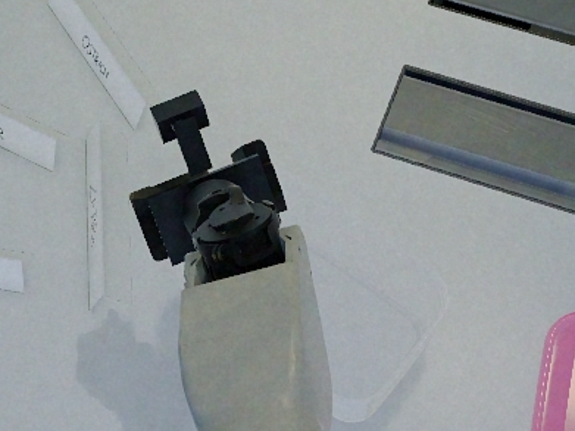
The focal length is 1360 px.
which of the point at (x=249, y=168) and the point at (x=413, y=394) does the camera see from farther away
point at (x=413, y=394)
Estimate the camera's range to the point at (x=61, y=18). In cm, please. Number only.
153
The point at (x=443, y=127) is how far from the point at (x=413, y=394) in cm? Number only.
30
